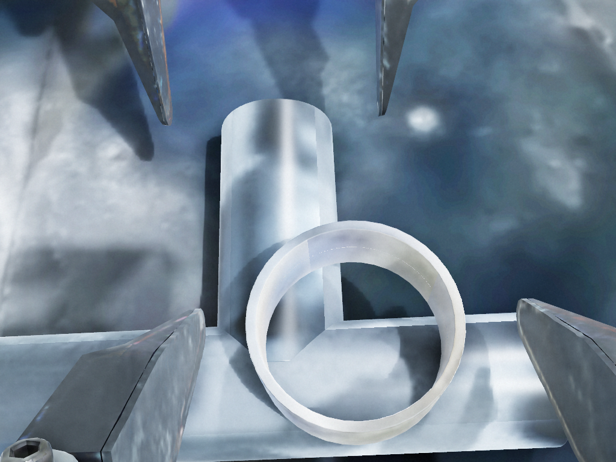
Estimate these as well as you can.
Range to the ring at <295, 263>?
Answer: about 14.6 cm
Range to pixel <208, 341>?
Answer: about 15.4 cm
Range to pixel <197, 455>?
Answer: about 15.1 cm
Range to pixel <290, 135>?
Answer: about 17.4 cm
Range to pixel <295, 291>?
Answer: about 15.6 cm
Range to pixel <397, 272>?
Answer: about 15.4 cm
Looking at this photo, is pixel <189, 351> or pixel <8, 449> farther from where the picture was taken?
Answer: pixel <189, 351>
